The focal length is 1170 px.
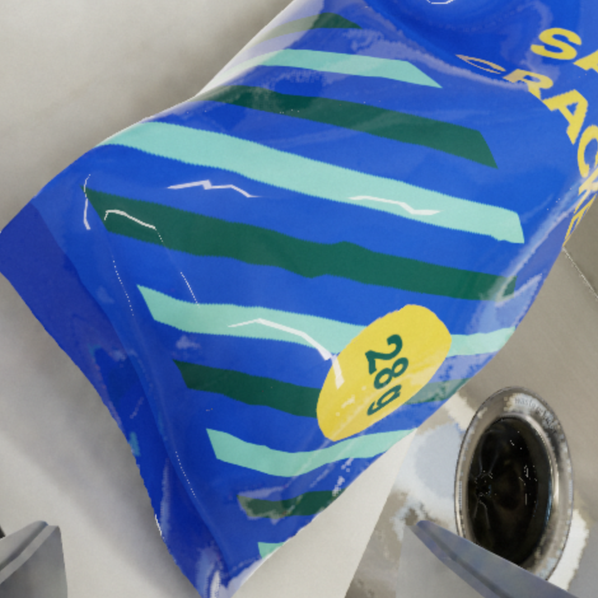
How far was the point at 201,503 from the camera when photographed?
24.1 centimetres

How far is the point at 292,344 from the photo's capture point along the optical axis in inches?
8.77

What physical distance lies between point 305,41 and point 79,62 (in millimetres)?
49

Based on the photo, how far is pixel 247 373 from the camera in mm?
223

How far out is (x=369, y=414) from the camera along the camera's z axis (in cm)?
24.8

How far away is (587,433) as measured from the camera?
0.710 metres

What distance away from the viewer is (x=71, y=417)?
0.238 meters

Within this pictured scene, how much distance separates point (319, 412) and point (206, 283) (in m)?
0.045

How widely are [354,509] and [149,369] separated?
4.05 inches

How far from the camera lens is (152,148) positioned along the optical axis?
0.640 ft

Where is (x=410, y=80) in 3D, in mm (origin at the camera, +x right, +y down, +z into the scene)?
(22, -43, 229)

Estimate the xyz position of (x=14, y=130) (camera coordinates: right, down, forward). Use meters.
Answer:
(-0.057, -0.034, 0.229)

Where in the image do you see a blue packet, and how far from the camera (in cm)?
(279, 292), 21.6 cm

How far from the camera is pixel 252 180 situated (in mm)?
203
